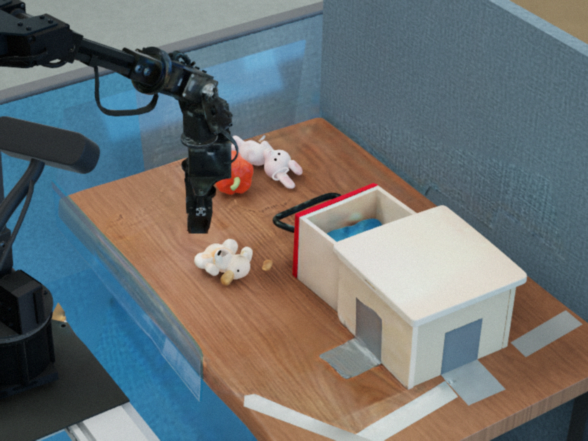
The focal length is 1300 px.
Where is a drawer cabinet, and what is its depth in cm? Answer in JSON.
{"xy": [432, 272], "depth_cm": 135.2}
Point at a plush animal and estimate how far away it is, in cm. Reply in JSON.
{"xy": [281, 163], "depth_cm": 166.6}
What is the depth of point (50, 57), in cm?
115.2
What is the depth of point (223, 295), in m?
1.48
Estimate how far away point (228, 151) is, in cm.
142.7
